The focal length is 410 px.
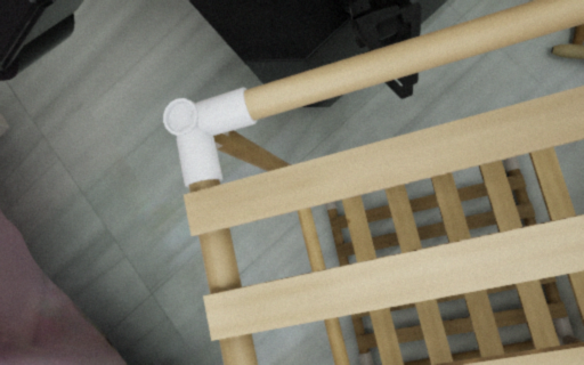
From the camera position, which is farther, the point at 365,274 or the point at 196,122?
the point at 196,122

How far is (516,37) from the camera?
0.197 metres

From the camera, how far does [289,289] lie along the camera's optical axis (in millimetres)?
200

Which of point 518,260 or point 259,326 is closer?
point 518,260

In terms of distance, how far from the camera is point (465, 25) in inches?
7.88

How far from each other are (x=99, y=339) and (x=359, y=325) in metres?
0.439

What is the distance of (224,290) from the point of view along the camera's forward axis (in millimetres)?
215

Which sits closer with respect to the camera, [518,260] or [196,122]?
[518,260]

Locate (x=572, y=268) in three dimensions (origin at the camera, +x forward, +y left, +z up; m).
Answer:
(0.173, -0.119, -0.037)

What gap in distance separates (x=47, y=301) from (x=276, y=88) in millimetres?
621

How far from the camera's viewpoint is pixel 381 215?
0.716 metres

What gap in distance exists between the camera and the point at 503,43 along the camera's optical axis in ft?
0.657

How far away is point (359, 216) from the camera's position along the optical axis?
0.472m

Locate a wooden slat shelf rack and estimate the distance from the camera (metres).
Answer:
(388,161), 0.195 metres

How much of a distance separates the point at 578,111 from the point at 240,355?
19.7cm

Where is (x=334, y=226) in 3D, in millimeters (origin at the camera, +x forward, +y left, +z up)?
(733, -77, -79)

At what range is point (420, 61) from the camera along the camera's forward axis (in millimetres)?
205

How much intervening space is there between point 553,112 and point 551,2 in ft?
0.179
